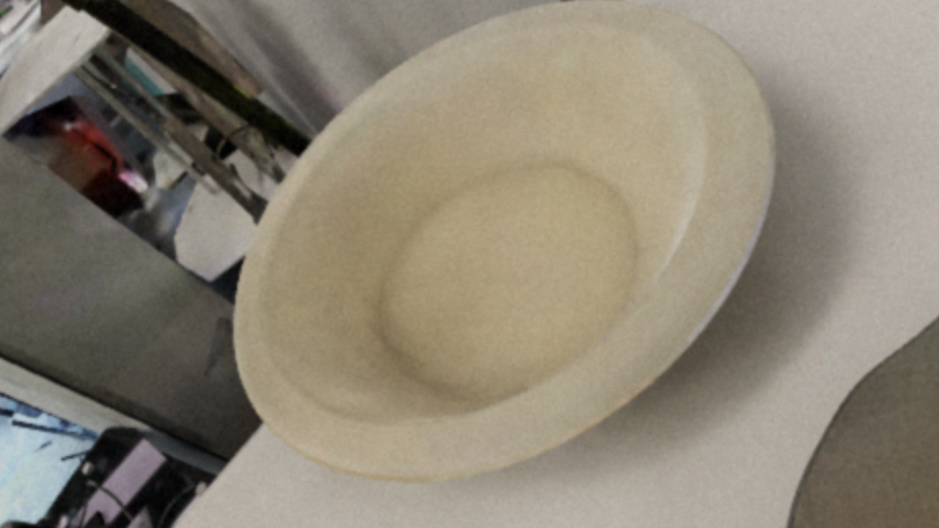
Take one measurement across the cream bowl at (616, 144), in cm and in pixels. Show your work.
Actual size ≈ 14.8 cm
Opposite edges: (253, 408), (754, 74)
Apparent size = √((754 − 253)² + (408 − 74)²) = 602 px
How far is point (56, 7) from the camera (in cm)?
113.3
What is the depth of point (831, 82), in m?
0.169
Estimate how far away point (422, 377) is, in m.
0.190
